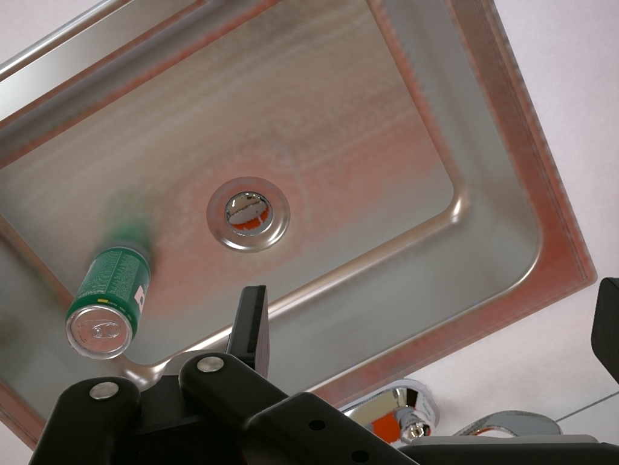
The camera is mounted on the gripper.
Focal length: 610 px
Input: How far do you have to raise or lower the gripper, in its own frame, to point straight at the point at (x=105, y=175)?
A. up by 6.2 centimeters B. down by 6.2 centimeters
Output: B
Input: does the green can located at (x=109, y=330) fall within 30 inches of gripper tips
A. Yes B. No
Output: A
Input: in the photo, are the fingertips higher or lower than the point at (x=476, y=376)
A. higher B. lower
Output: A
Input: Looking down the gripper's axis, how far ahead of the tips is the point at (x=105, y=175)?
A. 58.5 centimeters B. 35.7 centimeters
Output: B
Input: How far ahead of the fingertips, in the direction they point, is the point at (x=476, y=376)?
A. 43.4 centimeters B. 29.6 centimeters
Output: B
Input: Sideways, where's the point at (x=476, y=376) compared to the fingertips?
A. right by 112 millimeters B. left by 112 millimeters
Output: A
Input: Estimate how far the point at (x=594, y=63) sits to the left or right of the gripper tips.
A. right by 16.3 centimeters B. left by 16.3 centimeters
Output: A
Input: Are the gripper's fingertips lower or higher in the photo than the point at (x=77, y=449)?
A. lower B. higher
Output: B
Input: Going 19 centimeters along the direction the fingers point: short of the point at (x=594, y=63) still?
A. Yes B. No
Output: A
